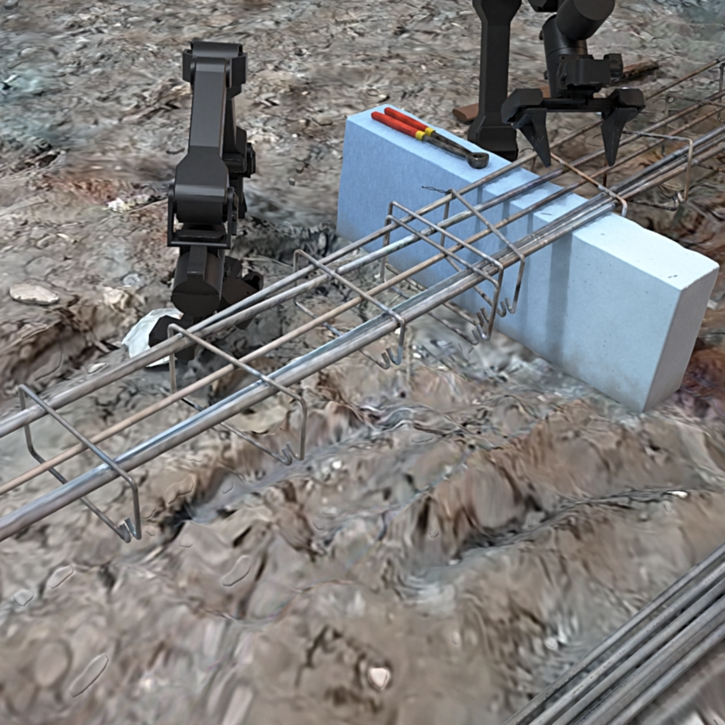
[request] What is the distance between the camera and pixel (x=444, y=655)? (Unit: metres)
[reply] 1.11 m
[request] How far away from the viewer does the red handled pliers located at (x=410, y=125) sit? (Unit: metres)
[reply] 1.62 m
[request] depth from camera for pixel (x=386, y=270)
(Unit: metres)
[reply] 1.68 m
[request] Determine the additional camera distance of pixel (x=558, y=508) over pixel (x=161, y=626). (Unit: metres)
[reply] 0.19 m
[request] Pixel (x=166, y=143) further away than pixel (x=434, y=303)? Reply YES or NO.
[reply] YES
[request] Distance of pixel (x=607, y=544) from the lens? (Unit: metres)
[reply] 1.25 m
